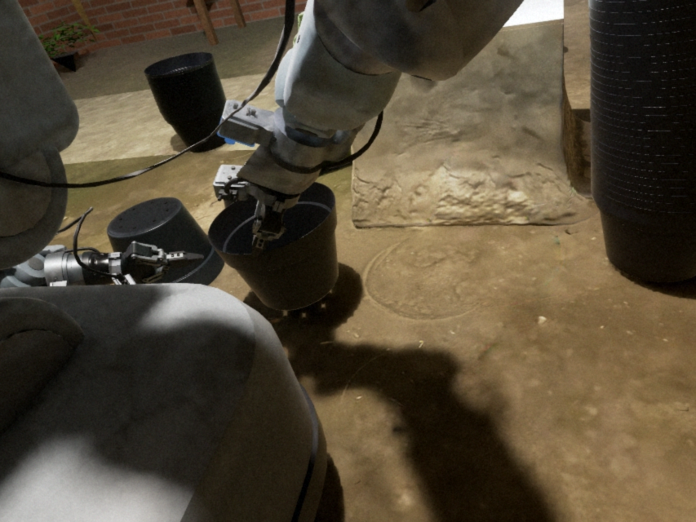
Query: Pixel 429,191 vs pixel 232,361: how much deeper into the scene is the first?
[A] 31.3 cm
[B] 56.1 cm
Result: B
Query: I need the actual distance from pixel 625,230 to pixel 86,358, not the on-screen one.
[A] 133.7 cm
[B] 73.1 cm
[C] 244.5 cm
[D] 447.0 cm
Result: B
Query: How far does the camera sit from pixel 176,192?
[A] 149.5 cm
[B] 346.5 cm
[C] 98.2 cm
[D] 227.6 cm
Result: A
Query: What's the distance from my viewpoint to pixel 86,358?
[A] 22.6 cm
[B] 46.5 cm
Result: B
